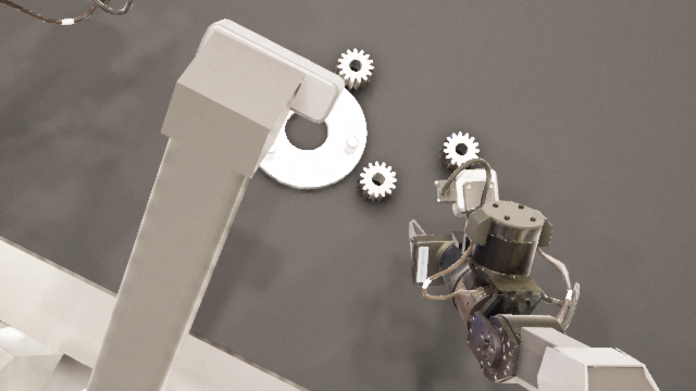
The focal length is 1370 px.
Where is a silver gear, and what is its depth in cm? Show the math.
Location: (381, 191)
Edge pixels: (360, 174), (393, 191)
Apparent span = sqrt((393 - 360)^2 + (191 - 174)^2) = 37 px
Physical span ≈ 4.3 cm
Depth = focal length * physical span / apparent span = 1370 * 4.3 / 37 = 159.2 cm
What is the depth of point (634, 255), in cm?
156.2
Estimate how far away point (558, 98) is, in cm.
160.9
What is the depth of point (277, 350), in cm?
147.7
